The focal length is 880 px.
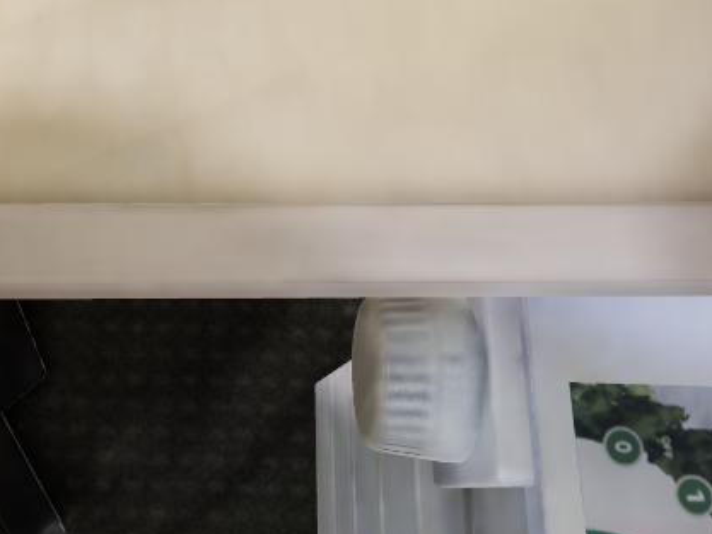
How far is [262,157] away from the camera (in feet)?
0.699

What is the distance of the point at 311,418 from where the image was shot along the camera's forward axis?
0.900 m

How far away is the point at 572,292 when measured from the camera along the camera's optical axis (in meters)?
0.231

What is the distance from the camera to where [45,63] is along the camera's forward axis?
20.7 cm

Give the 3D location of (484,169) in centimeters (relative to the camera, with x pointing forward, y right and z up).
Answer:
(22.3, 3.0, 2.5)

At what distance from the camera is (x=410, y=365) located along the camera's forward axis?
12.31 inches

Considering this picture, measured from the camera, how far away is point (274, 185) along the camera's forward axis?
0.212 m

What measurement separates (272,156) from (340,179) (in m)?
0.017

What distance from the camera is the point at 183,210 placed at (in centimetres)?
20.2

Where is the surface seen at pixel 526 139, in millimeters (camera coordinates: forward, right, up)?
(227, 40, 33)

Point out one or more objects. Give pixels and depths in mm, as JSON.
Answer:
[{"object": "wooden furniture", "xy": [432, 113], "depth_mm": 224}, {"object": "thermostat knob", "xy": [439, 371], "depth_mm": 313}]

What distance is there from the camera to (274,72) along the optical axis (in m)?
0.219
